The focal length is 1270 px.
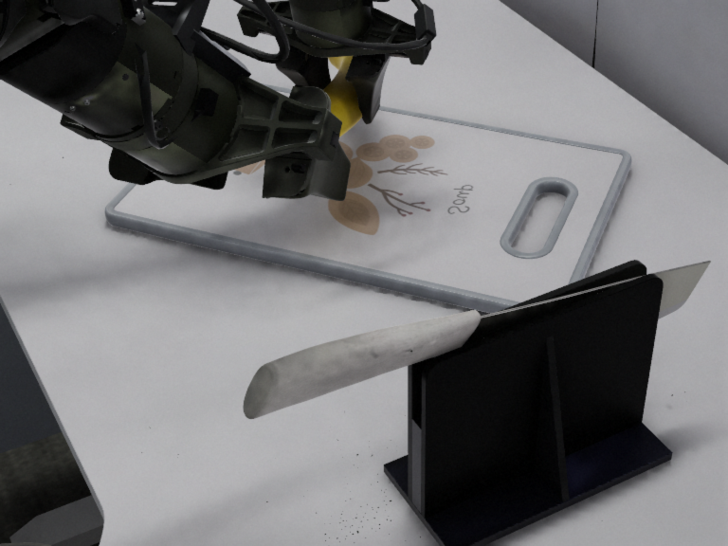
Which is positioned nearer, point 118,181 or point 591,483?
point 591,483

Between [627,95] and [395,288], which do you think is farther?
[627,95]

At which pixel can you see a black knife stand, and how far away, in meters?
[581,415], 0.752 meters

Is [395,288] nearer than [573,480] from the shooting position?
No

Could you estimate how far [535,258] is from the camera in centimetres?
91.5

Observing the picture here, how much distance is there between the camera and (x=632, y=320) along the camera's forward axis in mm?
725

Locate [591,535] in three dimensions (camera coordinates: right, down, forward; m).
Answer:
(0.131, 0.151, 0.728)

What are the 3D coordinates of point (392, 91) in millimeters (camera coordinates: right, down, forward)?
(26, -162, 1129)

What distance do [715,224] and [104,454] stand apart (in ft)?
1.59

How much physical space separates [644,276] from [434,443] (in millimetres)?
151

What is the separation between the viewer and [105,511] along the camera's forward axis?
0.75m

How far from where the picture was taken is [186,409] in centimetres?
81.6

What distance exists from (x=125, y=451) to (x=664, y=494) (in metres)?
0.33

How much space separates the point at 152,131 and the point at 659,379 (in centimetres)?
43.4

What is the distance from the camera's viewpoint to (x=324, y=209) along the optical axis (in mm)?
968

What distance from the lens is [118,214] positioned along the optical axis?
3.173 feet

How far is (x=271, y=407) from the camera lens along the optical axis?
2.045 feet

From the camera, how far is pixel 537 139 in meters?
1.04
